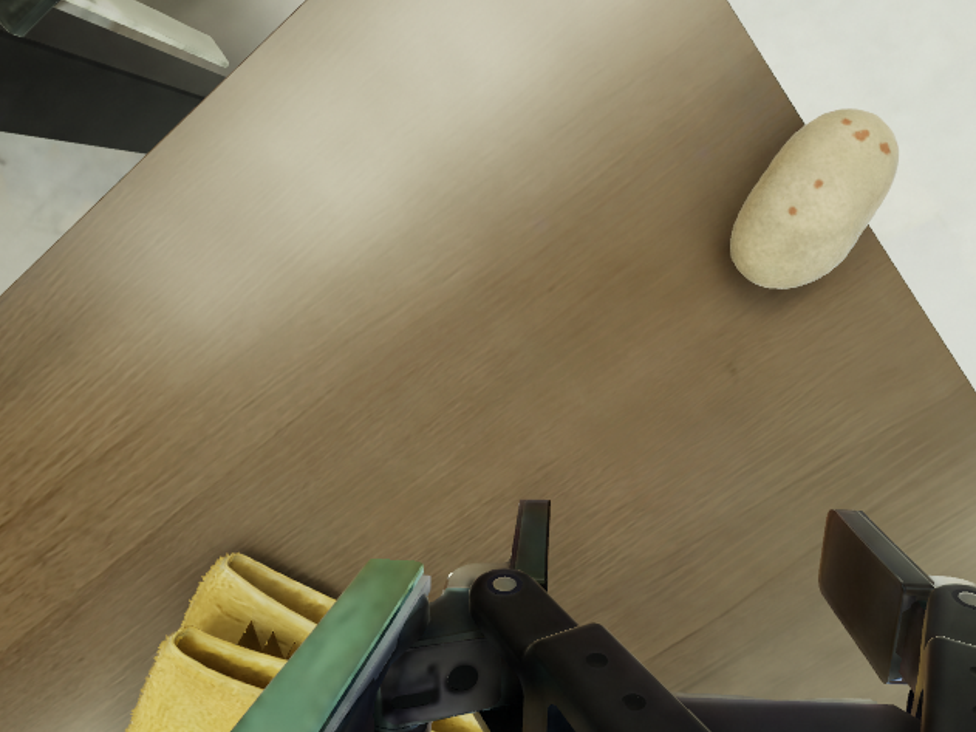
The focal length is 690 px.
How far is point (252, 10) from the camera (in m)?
0.878
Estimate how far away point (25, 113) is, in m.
0.457
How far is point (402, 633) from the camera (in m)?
0.105
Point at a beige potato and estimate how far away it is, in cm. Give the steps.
Position in the image: (825, 192)
Opposite edges: (768, 167), (862, 231)
Size in pixels = √((862 - 768)² + (231 - 167)²) = 114 px
True size ≈ 3.7 cm
Depth = focal length × true size / size in pixels = 690 × 3.7 / 114 = 22.4 cm
